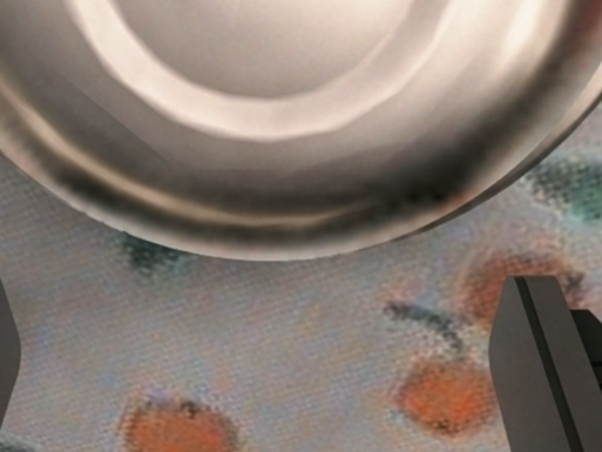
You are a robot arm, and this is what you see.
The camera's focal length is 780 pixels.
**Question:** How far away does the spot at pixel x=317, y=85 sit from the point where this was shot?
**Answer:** 9.1 cm.

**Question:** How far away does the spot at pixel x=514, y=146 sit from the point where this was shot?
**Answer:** 9.8 cm.

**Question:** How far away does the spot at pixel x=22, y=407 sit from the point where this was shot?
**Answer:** 17.4 cm.

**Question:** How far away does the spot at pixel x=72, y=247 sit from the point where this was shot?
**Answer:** 15.4 cm.

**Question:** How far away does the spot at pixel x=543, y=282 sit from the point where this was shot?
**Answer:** 12.1 cm.

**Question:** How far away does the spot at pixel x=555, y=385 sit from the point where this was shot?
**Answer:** 10.6 cm.

